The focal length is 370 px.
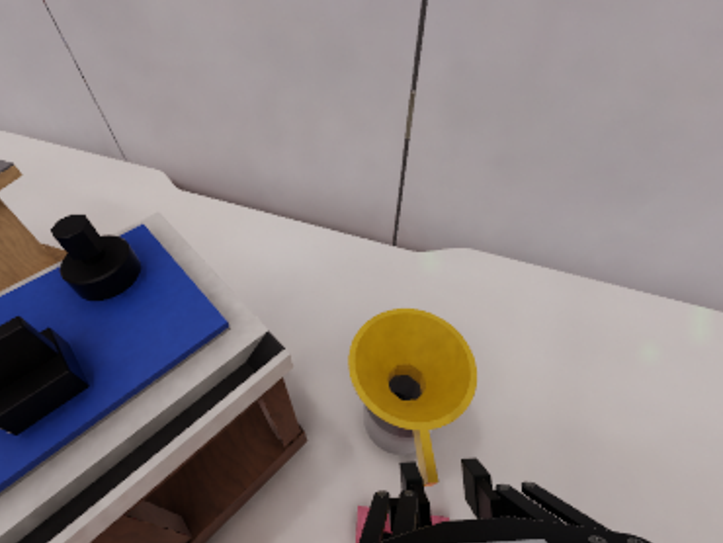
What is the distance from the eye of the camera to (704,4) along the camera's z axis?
0.211m

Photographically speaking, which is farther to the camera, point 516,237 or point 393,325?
point 516,237

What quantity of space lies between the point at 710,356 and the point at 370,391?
309 mm

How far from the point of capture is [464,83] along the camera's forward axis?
283 millimetres

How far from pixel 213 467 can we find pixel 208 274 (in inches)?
5.36

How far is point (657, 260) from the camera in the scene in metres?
0.348

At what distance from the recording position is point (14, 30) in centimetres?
38.7

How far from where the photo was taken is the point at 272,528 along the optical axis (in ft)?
0.827

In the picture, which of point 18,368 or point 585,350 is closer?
point 18,368

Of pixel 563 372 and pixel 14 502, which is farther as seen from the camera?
pixel 563 372

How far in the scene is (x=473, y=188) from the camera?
35.1 centimetres

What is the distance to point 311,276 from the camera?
0.378 m

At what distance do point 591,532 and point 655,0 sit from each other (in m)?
0.273

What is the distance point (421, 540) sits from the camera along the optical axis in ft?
0.407

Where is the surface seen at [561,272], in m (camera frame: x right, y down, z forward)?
(0.199, -0.002, 0.390)

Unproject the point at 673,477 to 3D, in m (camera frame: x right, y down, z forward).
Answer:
(0.210, 0.138, 0.281)

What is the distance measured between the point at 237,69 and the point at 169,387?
30.3cm
